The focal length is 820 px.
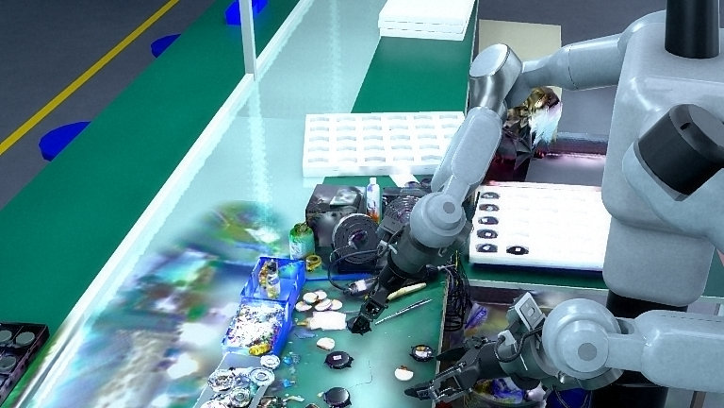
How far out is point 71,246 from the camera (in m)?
1.927

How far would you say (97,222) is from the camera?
202.0 cm

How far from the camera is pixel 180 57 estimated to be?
3.001 metres

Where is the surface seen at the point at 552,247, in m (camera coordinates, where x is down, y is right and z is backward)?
(0.109, 0.475, -2.045)

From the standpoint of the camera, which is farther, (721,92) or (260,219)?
(260,219)

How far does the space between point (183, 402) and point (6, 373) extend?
0.343 meters

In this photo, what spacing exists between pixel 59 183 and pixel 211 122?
0.478 meters

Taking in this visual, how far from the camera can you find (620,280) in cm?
128.1

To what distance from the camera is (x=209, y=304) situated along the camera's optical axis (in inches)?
68.15

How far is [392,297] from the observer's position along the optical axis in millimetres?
1726

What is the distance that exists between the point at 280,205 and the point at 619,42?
971 mm

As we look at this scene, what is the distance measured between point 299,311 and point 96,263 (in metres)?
0.508

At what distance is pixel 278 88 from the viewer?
2.737m

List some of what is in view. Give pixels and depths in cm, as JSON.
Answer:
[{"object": "blue parts bin", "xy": [281, 339], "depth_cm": 158.9}, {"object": "white bottle", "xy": [372, 193], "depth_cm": 189.9}, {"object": "white tray", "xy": [540, 217], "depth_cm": 216.4}]

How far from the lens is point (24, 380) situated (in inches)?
59.00

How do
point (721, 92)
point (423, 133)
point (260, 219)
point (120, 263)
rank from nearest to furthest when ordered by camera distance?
1. point (721, 92)
2. point (120, 263)
3. point (260, 219)
4. point (423, 133)

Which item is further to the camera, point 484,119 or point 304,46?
point 304,46

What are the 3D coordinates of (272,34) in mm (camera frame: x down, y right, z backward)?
(-659, -347, -3204)
